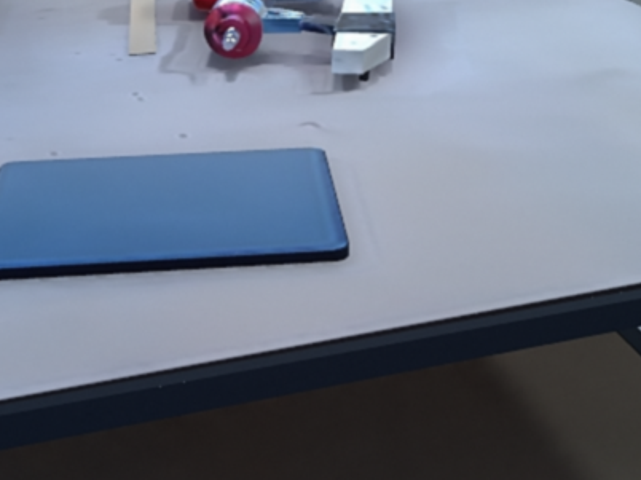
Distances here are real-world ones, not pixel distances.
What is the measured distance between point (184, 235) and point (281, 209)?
7.5 centimetres

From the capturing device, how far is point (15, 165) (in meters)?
0.820

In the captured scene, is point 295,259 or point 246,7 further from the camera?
point 246,7

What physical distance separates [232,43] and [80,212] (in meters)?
0.323

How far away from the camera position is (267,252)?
2.260 ft

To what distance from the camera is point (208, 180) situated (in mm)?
788

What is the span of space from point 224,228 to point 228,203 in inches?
1.57

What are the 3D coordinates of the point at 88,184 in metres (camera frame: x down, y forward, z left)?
(-0.043, 0.786, 0.177)

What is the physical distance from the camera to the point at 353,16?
1.061 m

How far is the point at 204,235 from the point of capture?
27.96 inches

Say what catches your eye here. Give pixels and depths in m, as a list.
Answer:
- blue tablet (283,209): 0.742 m

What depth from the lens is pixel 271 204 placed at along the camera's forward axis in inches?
29.50

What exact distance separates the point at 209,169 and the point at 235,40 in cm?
25.0

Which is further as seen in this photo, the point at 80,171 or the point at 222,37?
the point at 222,37

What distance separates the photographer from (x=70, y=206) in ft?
2.472

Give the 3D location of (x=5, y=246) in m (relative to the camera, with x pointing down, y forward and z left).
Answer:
(0.004, 0.702, 0.214)

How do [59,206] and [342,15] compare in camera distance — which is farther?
[342,15]

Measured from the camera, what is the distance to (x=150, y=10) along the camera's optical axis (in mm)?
1263
